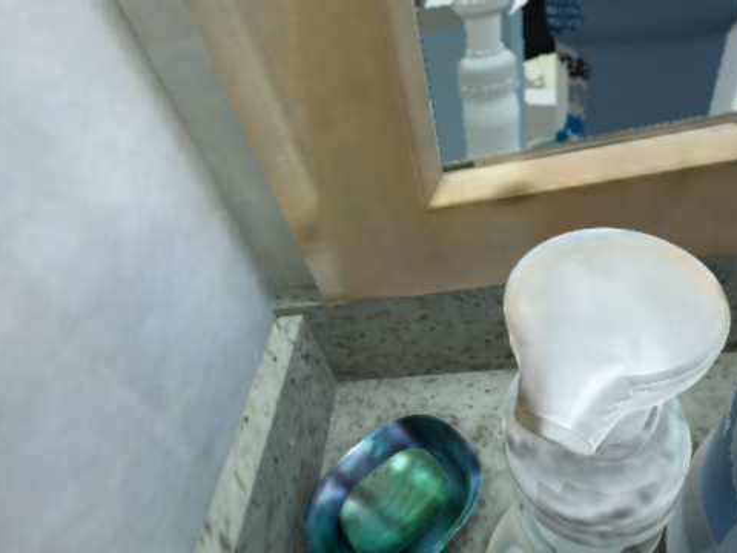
closer one? point (x=679, y=367) / point (x=324, y=367)
Options: point (x=324, y=367) | point (x=679, y=367)
point (x=679, y=367)
Kindly provide the distance between point (x=324, y=367) and point (x=679, y=367).
Options: 1061 mm | 2190 mm | 514 mm | 249 mm
249 mm
Figure out whether point (x=464, y=349) or point (x=125, y=59) is nearer the camera.
Options: point (x=125, y=59) | point (x=464, y=349)
point (x=125, y=59)
